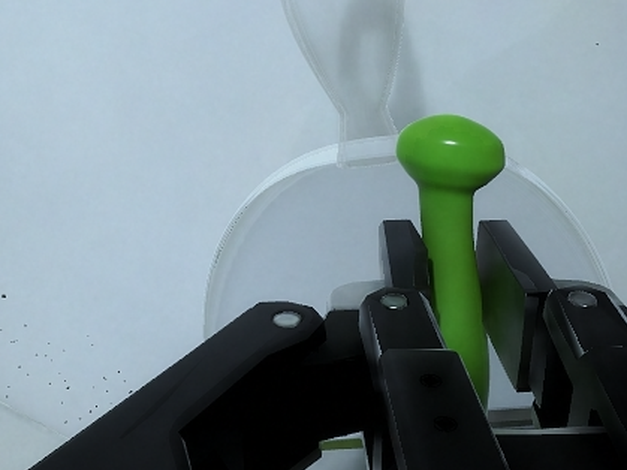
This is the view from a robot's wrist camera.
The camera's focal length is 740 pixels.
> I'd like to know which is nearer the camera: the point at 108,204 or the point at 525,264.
the point at 525,264
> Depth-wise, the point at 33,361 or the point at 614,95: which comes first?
the point at 614,95
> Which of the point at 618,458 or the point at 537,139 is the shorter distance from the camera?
the point at 618,458
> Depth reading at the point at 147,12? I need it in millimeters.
300mm
